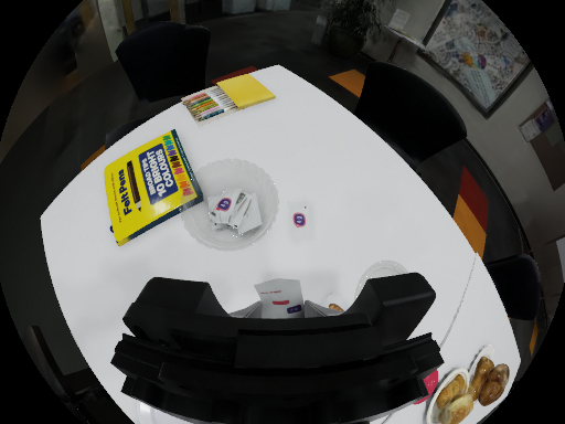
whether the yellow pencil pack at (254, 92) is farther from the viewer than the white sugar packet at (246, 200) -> yep
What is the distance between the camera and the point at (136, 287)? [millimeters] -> 225
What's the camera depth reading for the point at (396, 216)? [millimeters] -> 332
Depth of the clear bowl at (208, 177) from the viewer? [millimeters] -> 265
